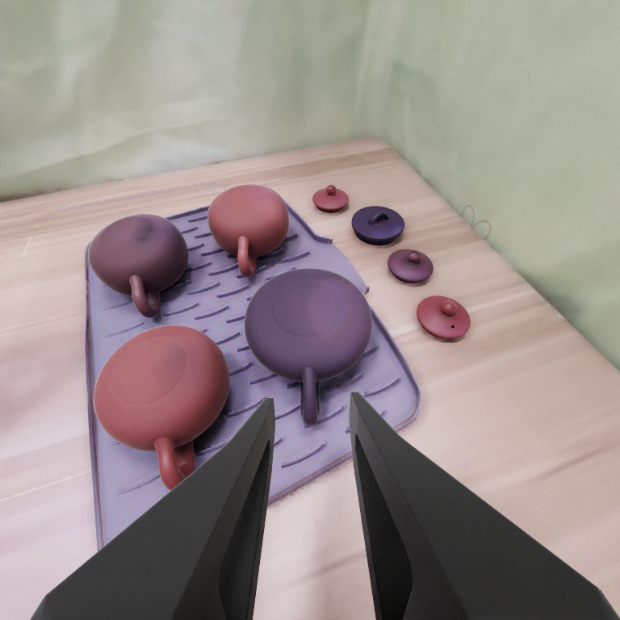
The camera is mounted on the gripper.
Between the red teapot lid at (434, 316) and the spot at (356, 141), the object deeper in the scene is the spot at (356, 141).
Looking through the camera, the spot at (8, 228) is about 13.8 inches away.
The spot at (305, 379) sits 7.3 inches from the camera.
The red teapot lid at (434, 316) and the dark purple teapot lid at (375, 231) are 4.7 inches apart.
